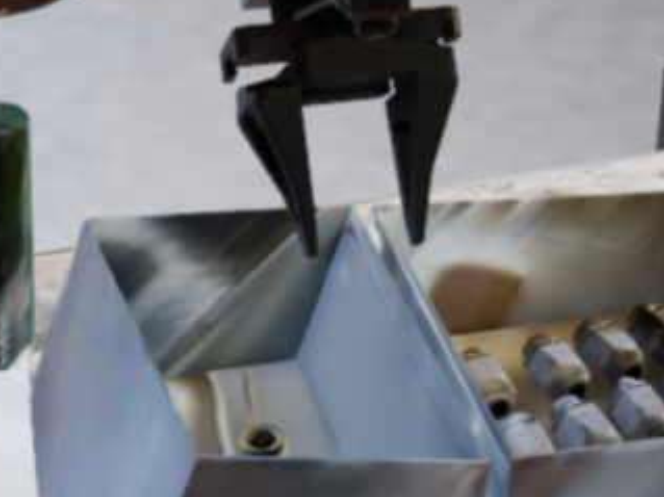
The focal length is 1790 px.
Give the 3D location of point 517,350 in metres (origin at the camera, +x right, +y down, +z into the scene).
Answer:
(0.103, 0.057, 1.002)

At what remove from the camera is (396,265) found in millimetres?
913

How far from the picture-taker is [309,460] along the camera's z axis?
2.331ft

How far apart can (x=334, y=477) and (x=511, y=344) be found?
12.21 inches

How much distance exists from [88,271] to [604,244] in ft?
0.97

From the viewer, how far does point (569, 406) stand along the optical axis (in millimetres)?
920

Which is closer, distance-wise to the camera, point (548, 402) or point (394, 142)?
point (394, 142)

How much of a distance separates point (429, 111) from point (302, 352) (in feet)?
0.78

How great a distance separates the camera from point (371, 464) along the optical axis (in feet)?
2.35

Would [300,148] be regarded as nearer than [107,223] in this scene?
Yes

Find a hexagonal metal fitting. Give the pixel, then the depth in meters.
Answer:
(658,327), 0.976 meters

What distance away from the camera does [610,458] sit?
0.74 m

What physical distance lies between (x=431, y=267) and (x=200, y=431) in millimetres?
157

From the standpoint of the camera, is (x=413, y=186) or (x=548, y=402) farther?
(x=548, y=402)

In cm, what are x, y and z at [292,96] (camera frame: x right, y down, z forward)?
(-1.7, -6.6, 77.6)

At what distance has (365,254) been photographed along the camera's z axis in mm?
923

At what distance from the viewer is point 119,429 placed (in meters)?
0.80

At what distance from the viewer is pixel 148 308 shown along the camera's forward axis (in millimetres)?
962
